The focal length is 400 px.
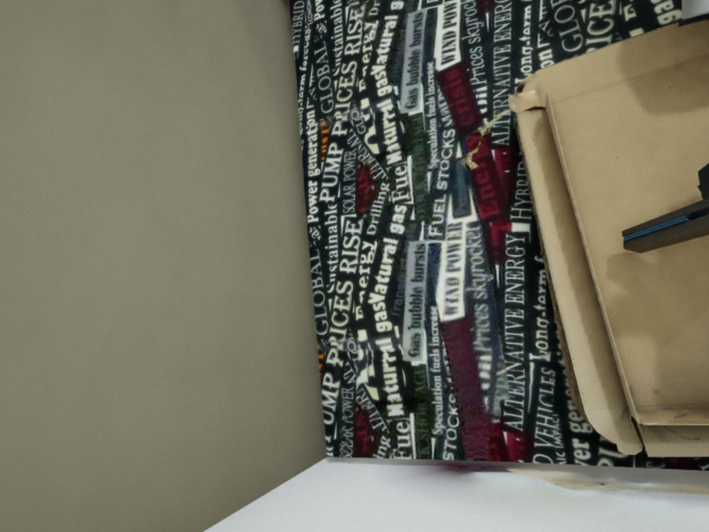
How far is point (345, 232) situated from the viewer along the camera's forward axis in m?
0.574

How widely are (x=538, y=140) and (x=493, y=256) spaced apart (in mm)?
139

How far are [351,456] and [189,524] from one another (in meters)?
0.235

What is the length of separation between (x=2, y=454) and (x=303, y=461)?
355 millimetres

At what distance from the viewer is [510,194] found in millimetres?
493

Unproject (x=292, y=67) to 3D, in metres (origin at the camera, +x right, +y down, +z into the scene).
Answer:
(-0.108, -0.344, 0.686)

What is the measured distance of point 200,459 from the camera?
1.205ft

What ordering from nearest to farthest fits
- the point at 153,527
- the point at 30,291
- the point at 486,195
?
the point at 30,291, the point at 153,527, the point at 486,195

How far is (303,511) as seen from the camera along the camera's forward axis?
0.388 meters

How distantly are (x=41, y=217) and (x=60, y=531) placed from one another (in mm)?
209

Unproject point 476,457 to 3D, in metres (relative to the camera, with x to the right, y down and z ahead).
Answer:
(0.141, 0.223, 0.473)

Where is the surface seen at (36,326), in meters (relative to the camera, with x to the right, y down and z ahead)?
(-0.212, 0.040, 0.258)

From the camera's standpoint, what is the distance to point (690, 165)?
389 mm

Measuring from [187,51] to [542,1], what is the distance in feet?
1.438

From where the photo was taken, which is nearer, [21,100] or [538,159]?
[21,100]

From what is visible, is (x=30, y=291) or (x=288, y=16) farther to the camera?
(x=288, y=16)

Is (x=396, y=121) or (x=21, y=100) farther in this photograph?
(x=396, y=121)

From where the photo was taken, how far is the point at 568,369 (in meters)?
0.437

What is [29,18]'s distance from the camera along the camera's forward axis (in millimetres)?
284

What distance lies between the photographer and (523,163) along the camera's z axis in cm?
49.2

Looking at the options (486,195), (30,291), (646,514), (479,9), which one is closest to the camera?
(30,291)

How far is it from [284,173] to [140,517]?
450 millimetres

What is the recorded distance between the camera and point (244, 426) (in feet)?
1.410
